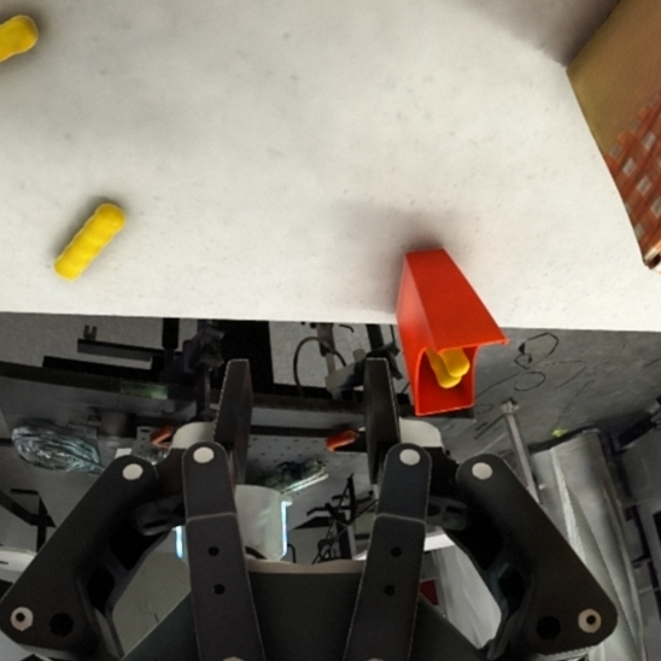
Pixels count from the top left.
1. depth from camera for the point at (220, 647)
2.9 in
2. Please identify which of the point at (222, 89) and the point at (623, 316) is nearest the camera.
The point at (222, 89)
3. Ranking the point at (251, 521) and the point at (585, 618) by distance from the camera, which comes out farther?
The point at (251, 521)
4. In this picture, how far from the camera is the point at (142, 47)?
5.4 in
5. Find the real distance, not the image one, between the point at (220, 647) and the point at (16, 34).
7.1 in
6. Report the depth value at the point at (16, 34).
4.3 in
